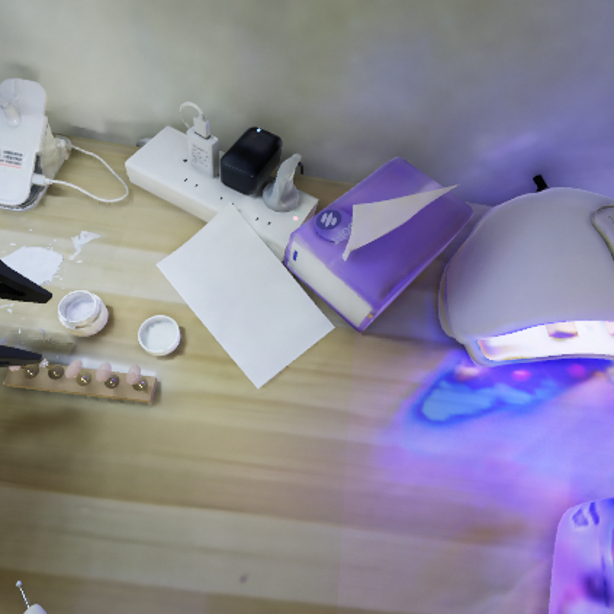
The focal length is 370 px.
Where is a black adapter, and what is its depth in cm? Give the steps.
Position in the image: (241, 163)
Endpoints: (229, 187), (272, 132)
Apparent size = sqrt((272 - 229)**2 + (187 - 132)**2) = 70 px
True size ~ 7.1 cm
Depth = focal length * true size / apparent size = 370 * 7.1 / 70 = 37.5 cm
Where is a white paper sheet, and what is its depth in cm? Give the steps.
Position in the image: (257, 285)
Endpoints: (195, 235), (295, 358)
Apparent size = sqrt((295 - 195)**2 + (358 - 235)**2) = 159 px
True size ~ 15.0 cm
Depth = focal length * true size / apparent size = 370 * 15.0 / 159 = 34.9 cm
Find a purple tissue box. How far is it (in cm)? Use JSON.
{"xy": [402, 208], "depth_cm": 27.5}
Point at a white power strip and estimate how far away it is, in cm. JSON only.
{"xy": [177, 179], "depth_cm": 36.7}
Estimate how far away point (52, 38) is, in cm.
34.8
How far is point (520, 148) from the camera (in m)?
0.387
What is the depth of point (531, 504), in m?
0.284
